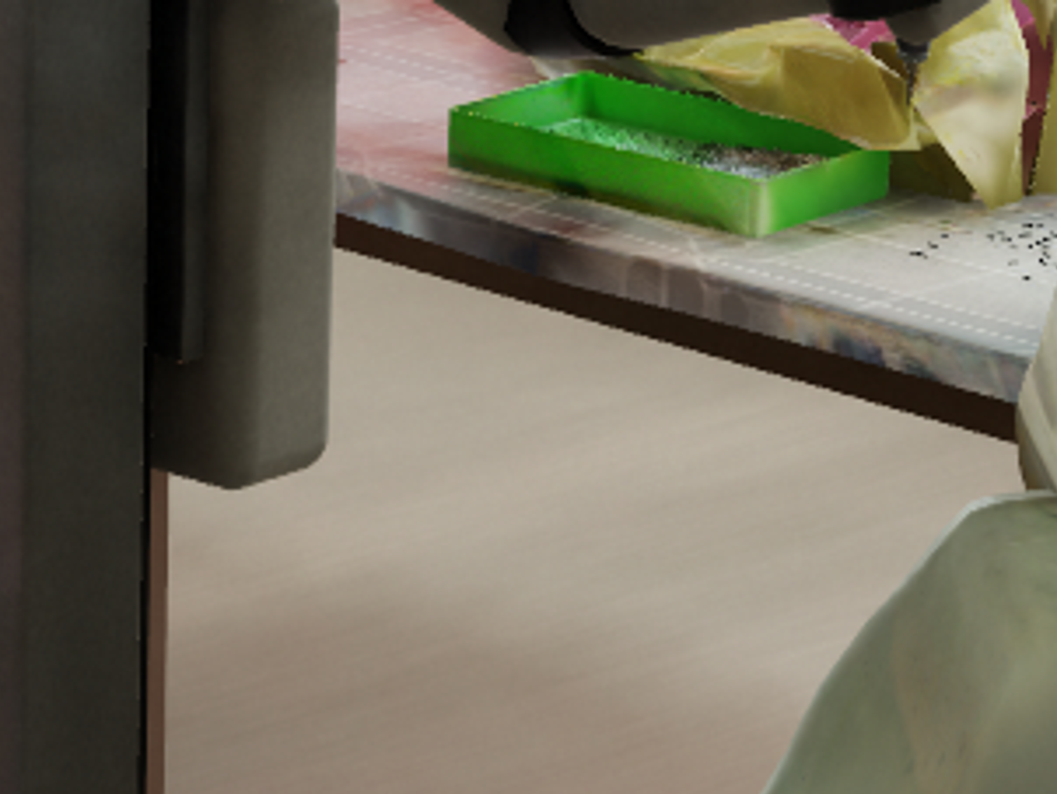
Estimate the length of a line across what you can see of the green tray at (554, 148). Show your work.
Physical size ≈ 27.5 cm
Edge pixels: (451, 105), (870, 200)
Size in the image = √((870 - 451)² + (200 - 105)²) = 430 px
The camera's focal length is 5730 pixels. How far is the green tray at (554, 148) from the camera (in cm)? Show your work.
Distance = focal length × physical size / size in the image = 5730 × 27.5 / 430 = 366.5 cm
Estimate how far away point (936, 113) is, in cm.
351.4
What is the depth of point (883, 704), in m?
3.061
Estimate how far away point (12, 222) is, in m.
3.078
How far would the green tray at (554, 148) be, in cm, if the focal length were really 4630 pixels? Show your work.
Distance = focal length × physical size / size in the image = 4630 × 27.5 / 430 = 296.1 cm
